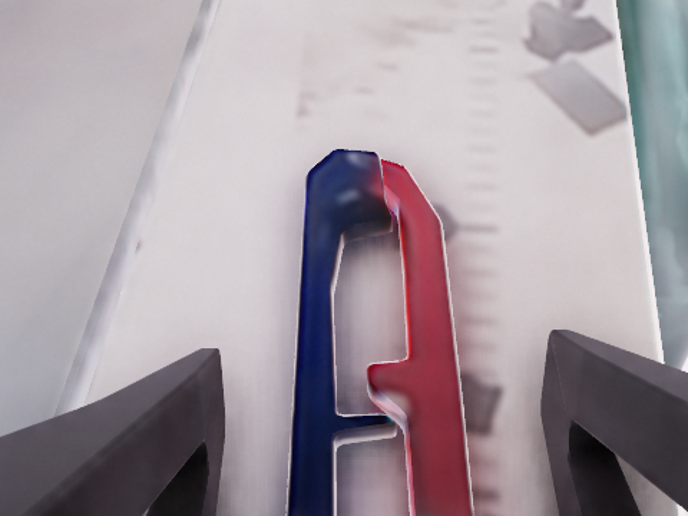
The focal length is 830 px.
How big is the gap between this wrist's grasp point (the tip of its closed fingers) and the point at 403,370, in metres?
0.009

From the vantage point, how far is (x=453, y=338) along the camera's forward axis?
0.431 ft

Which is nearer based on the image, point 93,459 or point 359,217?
point 93,459

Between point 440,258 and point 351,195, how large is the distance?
21 millimetres

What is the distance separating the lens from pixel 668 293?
0.311m

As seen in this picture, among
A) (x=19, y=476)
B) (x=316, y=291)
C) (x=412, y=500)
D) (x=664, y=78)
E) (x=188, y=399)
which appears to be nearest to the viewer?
(x=19, y=476)

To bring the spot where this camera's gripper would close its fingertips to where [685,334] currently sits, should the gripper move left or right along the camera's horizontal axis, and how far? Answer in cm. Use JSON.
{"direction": "right", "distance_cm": 13.2}

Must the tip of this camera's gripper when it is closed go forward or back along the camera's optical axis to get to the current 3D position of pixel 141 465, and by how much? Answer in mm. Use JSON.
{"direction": "back", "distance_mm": 42}

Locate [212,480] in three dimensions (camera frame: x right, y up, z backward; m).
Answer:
(-0.018, -0.030, -0.111)

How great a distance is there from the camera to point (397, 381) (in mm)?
127

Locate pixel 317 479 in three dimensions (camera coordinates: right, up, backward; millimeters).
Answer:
(-4, -31, -118)

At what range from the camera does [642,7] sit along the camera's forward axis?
25.4 centimetres

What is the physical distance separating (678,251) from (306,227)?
0.675ft

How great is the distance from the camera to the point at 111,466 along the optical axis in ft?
0.229

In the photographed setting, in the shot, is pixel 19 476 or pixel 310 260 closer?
pixel 19 476

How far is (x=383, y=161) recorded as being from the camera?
0.155 meters

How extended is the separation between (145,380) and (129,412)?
0.014m

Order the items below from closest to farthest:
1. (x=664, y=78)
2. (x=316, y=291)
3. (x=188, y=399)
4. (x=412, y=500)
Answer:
(x=188, y=399)
(x=412, y=500)
(x=316, y=291)
(x=664, y=78)

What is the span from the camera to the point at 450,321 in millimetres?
133

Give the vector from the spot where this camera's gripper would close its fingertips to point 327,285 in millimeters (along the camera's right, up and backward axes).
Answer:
(-8, 13, -18)

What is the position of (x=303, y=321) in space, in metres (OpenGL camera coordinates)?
(-0.007, -0.010, -0.134)

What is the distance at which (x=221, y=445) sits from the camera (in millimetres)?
119

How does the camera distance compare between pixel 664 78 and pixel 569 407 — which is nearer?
pixel 569 407

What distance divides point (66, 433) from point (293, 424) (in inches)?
2.11

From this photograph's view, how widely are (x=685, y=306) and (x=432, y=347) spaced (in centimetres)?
22.9

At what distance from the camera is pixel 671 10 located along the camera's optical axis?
0.984ft
